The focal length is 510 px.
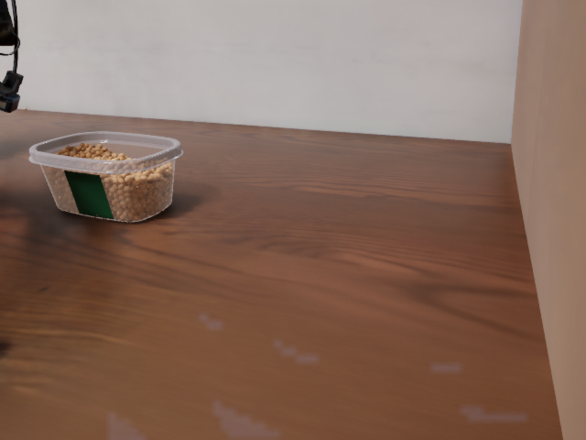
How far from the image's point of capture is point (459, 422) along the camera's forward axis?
0.946 ft

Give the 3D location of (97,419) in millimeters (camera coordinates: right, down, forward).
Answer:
(-112, 114, 292)

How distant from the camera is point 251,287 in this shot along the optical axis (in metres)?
0.430

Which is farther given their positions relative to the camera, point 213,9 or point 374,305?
point 213,9

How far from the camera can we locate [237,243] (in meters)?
0.512

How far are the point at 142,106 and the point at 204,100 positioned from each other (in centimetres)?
15.6

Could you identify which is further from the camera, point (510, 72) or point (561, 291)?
point (510, 72)

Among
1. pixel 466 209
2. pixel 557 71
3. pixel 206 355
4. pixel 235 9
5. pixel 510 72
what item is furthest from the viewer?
pixel 235 9

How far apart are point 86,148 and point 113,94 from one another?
0.550m

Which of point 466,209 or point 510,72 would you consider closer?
point 466,209

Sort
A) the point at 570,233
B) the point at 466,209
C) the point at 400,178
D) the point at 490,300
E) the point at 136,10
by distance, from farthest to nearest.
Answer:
1. the point at 136,10
2. the point at 400,178
3. the point at 466,209
4. the point at 490,300
5. the point at 570,233

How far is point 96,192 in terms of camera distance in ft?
1.794

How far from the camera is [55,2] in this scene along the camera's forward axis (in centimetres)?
109.4

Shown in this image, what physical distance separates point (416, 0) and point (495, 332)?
2.185 ft

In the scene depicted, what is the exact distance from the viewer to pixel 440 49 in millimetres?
870

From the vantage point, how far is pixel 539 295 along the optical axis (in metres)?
0.402

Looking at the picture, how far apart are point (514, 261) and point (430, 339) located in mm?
161

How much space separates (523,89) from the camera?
0.667 meters

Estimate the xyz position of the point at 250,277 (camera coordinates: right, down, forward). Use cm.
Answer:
(-3.7, 5.0, 44.7)

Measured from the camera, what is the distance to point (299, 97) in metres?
0.986

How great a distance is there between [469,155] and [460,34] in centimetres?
20.9

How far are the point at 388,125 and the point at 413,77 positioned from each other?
95mm

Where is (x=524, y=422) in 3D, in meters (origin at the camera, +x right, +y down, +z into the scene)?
(0.130, 0.114, 0.288)
